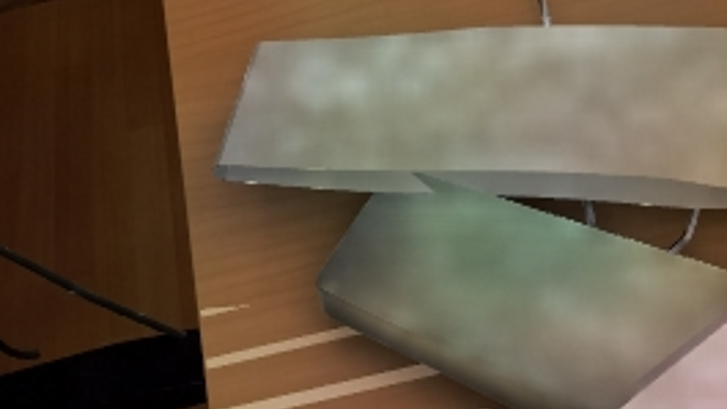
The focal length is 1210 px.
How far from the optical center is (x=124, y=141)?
1.629m

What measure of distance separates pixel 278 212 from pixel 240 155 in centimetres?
3.0

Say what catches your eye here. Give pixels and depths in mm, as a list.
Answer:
- long paper strip (544, 102): 354 mm
- pale green eraser (541, 349): 304 mm

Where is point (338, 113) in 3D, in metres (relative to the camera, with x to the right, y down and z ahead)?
(-0.007, -0.027, 0.362)

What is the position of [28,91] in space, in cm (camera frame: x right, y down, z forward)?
(-48.7, -16.4, 174.7)

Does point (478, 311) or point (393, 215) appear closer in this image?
point (478, 311)

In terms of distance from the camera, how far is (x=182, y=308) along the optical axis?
1390 mm

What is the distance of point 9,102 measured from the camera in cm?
173.5

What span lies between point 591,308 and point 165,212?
1240 millimetres

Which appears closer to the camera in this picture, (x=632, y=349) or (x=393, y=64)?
(x=632, y=349)

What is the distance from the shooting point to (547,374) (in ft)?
0.979

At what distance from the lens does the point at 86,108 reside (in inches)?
66.78

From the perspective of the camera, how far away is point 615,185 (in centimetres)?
35.0

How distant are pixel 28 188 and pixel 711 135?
1.363 m

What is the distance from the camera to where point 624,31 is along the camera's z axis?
382mm

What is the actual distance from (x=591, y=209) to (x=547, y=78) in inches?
1.63

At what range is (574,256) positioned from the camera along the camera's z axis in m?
0.325

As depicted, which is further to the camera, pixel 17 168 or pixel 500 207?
pixel 17 168
